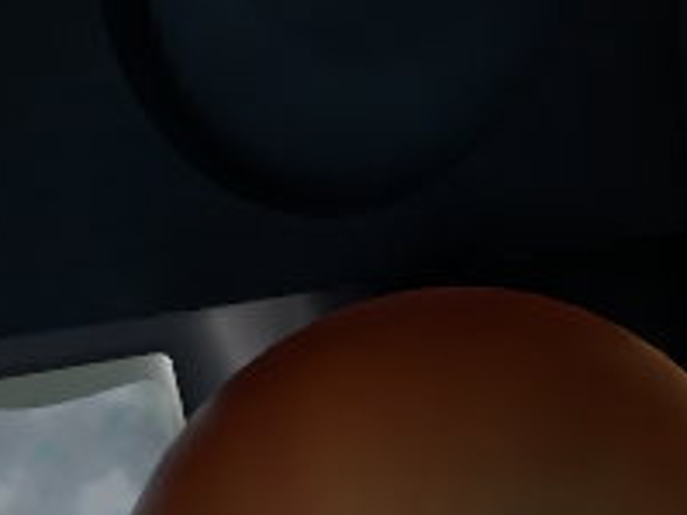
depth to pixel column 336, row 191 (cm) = 14.6
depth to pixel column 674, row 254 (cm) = 14.2
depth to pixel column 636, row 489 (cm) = 6.9
